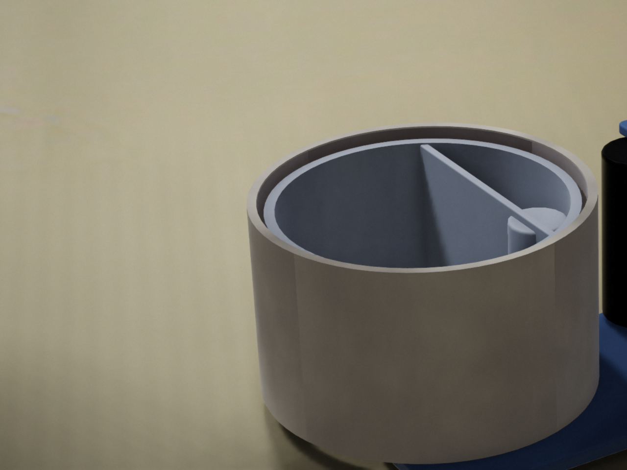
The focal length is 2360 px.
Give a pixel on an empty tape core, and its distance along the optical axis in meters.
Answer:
(339, 360), 0.521 meters

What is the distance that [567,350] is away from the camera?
52.9 cm

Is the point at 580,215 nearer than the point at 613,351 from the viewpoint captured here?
Yes

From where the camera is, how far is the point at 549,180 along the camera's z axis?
556mm

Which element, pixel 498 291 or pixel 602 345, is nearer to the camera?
pixel 498 291

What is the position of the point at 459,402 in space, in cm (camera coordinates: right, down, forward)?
(3.2, 3.7, 52.0)

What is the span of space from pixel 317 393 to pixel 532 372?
4.8 cm

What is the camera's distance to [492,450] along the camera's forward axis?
52.7 centimetres

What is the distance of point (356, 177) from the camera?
573 millimetres

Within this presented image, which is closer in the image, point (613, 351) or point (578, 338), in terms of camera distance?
point (578, 338)

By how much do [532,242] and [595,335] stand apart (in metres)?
0.029

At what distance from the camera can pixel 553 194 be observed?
21.89 inches

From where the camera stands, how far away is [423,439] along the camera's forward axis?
0.523 m

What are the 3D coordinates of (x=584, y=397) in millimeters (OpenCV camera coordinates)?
(62, 37, 542)

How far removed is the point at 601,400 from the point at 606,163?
0.187 ft

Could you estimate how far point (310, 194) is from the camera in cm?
56.5

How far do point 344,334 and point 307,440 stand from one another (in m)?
0.033

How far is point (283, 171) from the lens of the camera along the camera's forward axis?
561 millimetres
